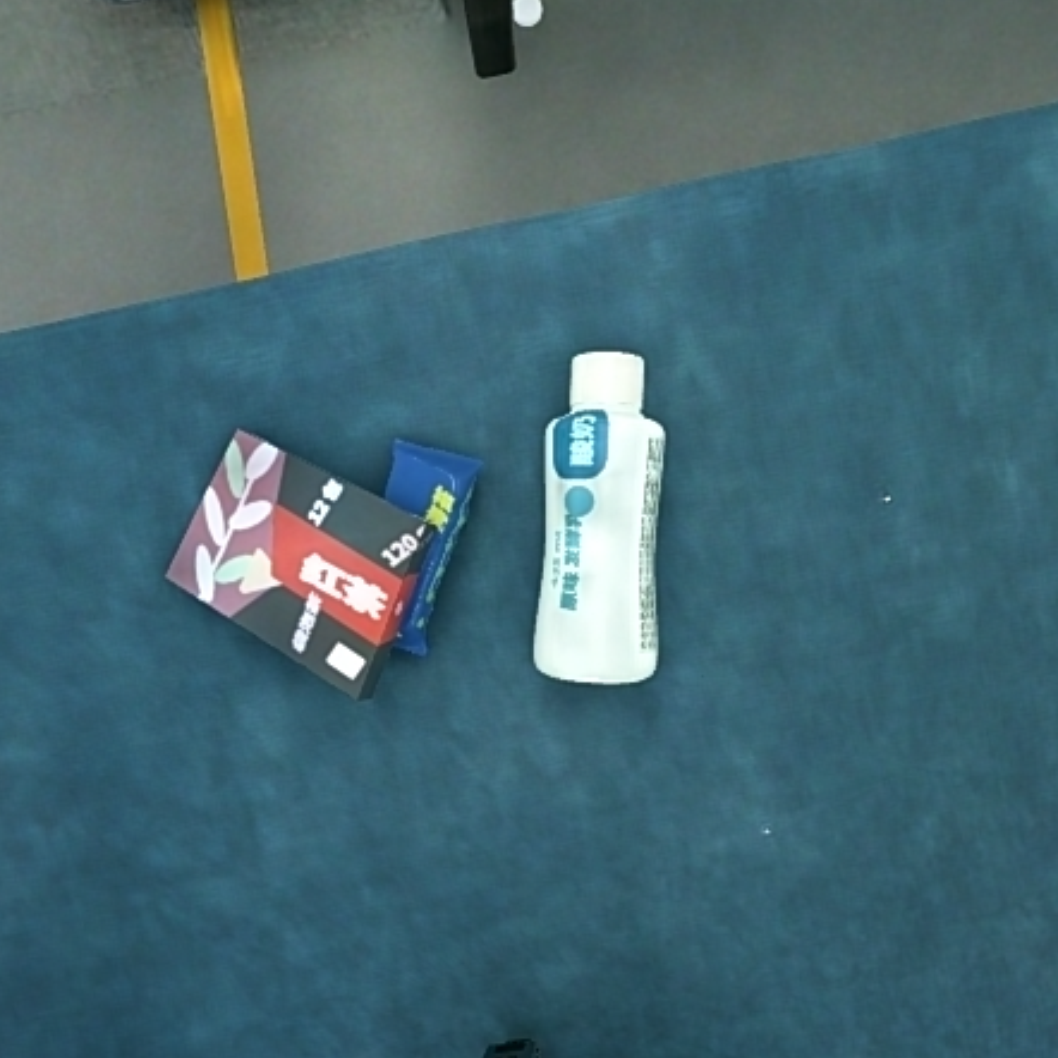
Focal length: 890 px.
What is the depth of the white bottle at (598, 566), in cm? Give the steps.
Physical size: about 14.2 cm
Edges: (594, 681), (604, 402)
Apparent size = sqrt((604 - 594)^2 + (681 - 402)^2) = 279 px
Depth = focal length * physical size / apparent size = 890 * 14.2 / 279 = 45.3 cm
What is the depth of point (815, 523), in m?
0.502
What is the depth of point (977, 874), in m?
0.503
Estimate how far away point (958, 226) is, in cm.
49.3
